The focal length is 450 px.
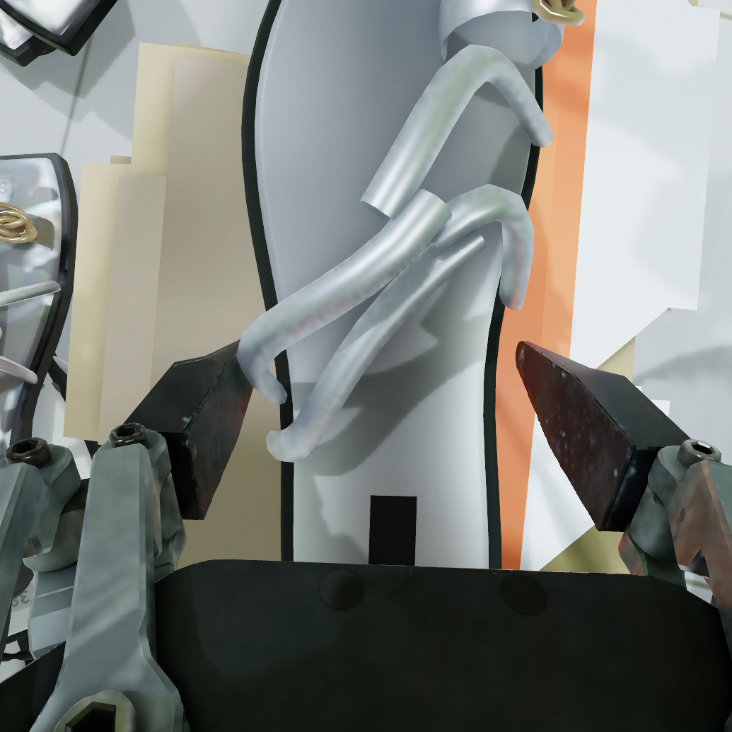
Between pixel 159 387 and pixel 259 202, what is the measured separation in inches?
2.55

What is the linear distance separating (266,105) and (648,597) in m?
0.134

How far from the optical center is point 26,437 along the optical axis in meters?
0.241

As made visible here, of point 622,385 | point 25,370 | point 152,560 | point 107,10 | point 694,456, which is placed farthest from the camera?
point 107,10

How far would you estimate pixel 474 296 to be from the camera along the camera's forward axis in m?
0.125

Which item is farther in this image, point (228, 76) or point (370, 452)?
point (228, 76)

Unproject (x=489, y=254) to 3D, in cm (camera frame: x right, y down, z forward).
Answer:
(3.5, -3.1, 12.7)

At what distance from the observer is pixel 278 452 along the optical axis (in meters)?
0.112

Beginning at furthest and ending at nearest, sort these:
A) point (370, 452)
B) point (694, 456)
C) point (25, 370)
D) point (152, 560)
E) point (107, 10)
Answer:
point (107, 10) → point (25, 370) → point (370, 452) → point (694, 456) → point (152, 560)

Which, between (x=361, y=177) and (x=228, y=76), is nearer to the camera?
(x=361, y=177)

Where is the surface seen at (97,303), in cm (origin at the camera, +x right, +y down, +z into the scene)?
(-13.7, -3.2, 22.7)

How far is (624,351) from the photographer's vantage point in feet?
0.803

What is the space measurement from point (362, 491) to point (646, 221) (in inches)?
8.74

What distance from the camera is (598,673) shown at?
42 millimetres

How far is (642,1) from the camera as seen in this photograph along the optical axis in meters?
0.241

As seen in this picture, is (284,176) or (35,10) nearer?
(284,176)

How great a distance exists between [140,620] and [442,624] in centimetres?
2.8

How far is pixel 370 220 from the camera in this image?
12.5 centimetres

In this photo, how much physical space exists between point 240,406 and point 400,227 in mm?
57

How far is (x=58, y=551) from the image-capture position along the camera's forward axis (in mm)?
67

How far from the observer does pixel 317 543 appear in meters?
0.121

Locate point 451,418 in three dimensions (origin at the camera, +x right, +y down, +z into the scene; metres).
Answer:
(0.023, 0.014, 0.121)

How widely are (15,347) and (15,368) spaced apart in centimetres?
3.0
